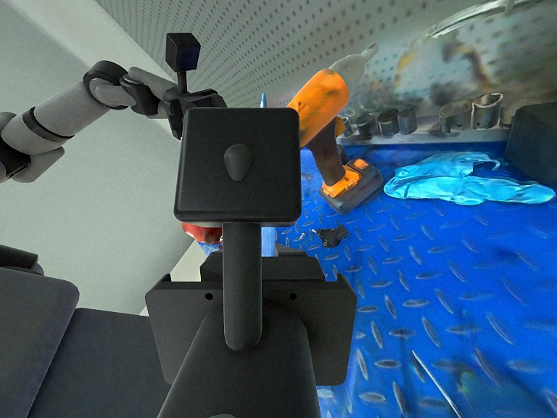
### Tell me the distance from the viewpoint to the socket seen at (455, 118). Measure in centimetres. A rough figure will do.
Its depth is about 28 cm.

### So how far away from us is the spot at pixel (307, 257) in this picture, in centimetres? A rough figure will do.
Maybe 11 cm.

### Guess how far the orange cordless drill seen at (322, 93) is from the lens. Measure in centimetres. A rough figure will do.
It's about 22 cm away.

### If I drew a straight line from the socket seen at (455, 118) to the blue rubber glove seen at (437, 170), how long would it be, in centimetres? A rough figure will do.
Looks like 8 cm.

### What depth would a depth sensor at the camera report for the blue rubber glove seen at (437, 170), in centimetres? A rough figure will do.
That's 30 cm.

